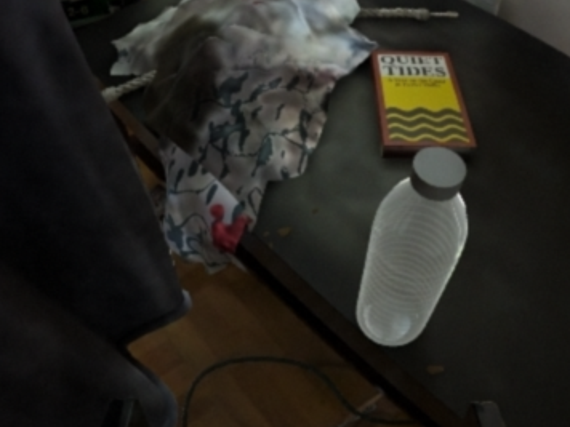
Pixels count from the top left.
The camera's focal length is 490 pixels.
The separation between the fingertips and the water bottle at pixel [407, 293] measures 0.195 m.
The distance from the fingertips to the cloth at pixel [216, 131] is 0.421 m.
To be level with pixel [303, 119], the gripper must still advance 0.430 m.
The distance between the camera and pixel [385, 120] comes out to 0.546 m.
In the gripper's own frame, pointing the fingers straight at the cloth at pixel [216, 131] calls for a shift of 0.105 m to the left and 0.069 m down.
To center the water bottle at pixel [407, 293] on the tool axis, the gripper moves 0.062 m to the right and 0.093 m down.
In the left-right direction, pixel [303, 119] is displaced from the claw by 0.013 m to the left.
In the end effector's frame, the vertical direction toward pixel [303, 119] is down.
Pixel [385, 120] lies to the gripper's right.
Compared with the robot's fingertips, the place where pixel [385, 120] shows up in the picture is higher.
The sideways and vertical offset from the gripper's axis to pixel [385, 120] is 0.078 m to the right and 0.066 m down.
